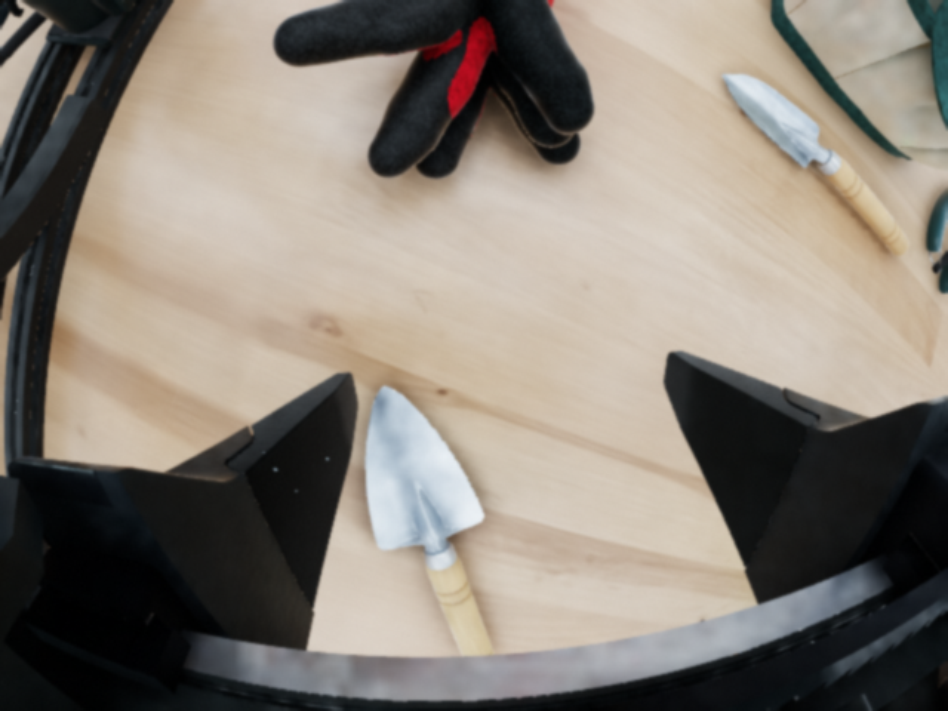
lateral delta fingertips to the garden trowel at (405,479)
left by 0.039 metres
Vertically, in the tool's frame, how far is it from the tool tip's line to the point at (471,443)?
down by 0.065 metres
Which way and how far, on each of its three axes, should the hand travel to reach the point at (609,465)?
right by 0.056 metres, down by 0.081 metres and forward by 0.060 metres
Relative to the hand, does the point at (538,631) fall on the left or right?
right
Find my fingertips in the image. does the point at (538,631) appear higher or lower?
lower
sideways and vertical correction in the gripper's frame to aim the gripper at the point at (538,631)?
right by 0.026 metres and down by 0.177 metres
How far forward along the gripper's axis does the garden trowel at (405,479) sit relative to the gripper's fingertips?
0.052 metres
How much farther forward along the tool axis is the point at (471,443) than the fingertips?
0.061 metres
